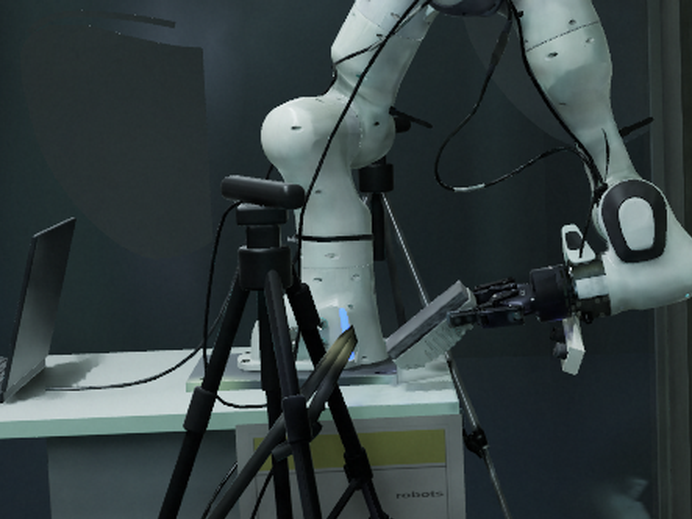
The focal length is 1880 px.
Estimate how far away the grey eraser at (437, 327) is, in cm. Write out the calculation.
Physical size ~ 14.1 cm
Opposite edges: (395, 362), (474, 297)
Size in the image = sqrt((474 - 395)**2 + (362 - 297)**2) = 102 px
Distance from the camera = focal length * physical size / size in the image = 1880 * 14.1 / 102 = 259.9 cm
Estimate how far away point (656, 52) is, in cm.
401.6
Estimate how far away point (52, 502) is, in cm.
259.5
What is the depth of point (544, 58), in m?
2.522
